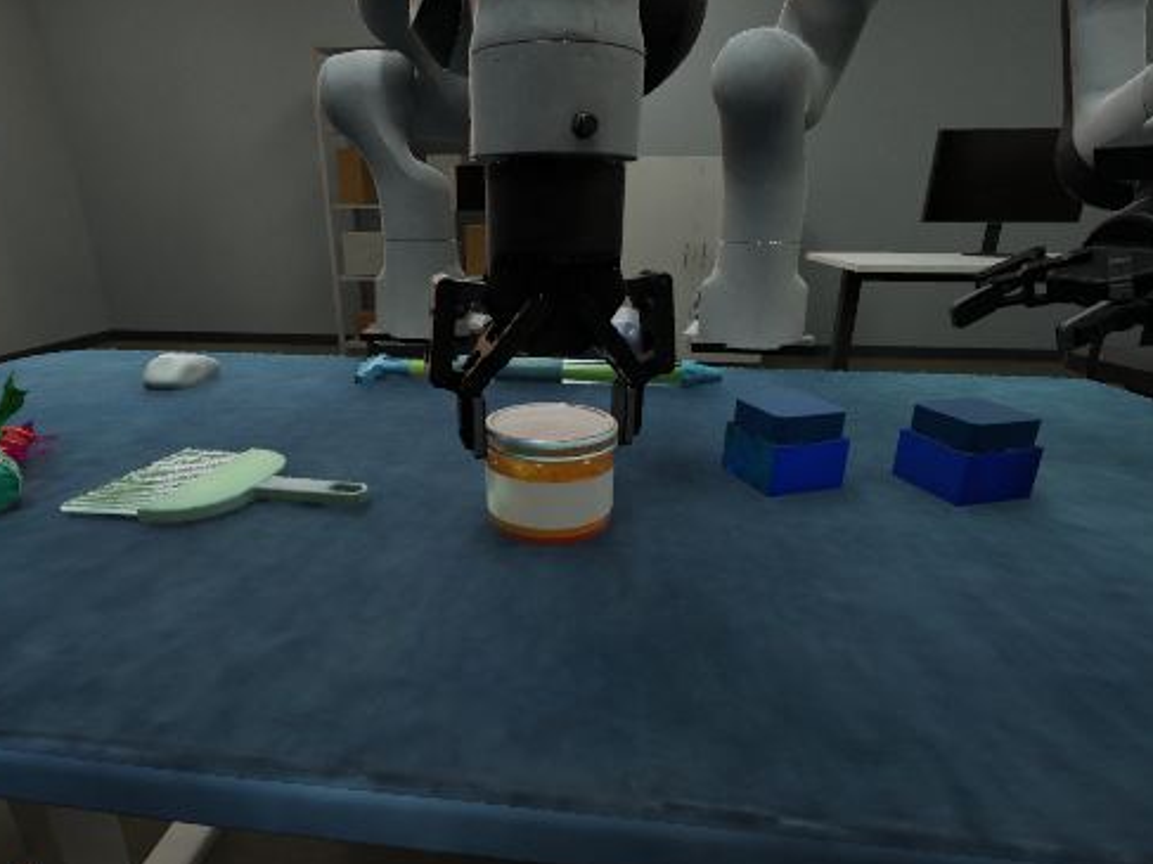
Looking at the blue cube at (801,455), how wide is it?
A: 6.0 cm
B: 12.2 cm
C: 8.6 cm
C
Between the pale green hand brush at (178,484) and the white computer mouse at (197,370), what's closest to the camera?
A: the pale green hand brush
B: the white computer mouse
A
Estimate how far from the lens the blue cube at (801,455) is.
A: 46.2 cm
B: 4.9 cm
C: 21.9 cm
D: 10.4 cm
A
